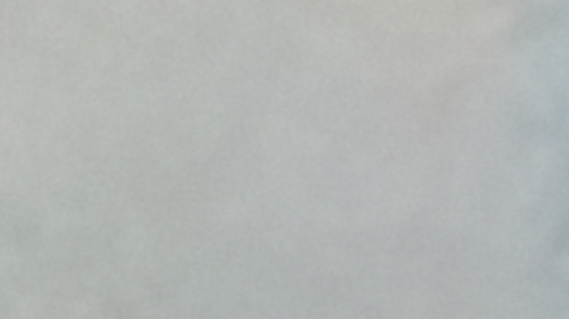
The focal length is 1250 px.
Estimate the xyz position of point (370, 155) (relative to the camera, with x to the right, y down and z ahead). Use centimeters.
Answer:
(0.8, 0.0, 11.7)

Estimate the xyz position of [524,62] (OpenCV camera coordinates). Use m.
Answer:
(0.021, -0.009, 0.110)

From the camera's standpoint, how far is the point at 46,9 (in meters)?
0.117

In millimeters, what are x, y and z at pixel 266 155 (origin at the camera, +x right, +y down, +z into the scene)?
(-2, 0, 120)

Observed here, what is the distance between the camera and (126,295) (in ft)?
0.429

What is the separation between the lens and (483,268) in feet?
0.396

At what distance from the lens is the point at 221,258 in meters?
0.126

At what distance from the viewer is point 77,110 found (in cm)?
12.1

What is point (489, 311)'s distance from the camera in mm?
123

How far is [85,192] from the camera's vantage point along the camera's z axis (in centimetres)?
12.6

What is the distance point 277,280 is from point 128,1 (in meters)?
0.032

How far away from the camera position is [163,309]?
131mm

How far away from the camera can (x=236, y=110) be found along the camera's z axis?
0.387ft
